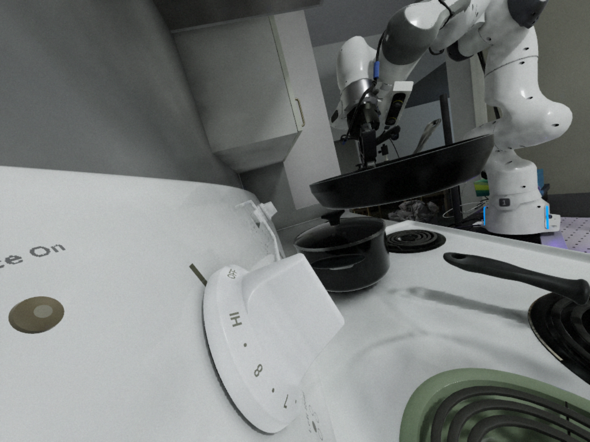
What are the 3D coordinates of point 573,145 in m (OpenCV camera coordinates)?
(1.487, -0.401, 1.008)

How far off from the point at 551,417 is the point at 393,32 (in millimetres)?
596

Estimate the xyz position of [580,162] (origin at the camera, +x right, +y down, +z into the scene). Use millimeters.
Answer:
(1514, -310, 1002)

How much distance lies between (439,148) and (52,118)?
1.671 feet

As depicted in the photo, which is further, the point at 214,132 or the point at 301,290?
the point at 214,132

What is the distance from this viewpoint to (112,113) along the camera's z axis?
19.8 cm

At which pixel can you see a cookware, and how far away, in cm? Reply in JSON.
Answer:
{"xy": [324, 240], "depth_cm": 40.9}

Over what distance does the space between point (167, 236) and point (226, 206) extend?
10.0 cm

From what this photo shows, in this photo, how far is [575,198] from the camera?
925 millimetres

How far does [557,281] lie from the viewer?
0.233 metres

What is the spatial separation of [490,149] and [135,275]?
33.7 cm

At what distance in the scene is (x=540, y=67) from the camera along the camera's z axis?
1039 millimetres

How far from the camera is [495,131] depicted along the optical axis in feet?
2.001

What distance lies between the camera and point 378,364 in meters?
0.259

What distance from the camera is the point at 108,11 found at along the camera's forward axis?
0.821 feet

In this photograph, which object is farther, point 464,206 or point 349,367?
point 464,206

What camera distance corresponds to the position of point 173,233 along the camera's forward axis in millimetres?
64

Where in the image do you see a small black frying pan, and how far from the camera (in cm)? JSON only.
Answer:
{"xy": [555, 284], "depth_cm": 23.2}

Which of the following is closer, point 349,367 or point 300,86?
point 349,367
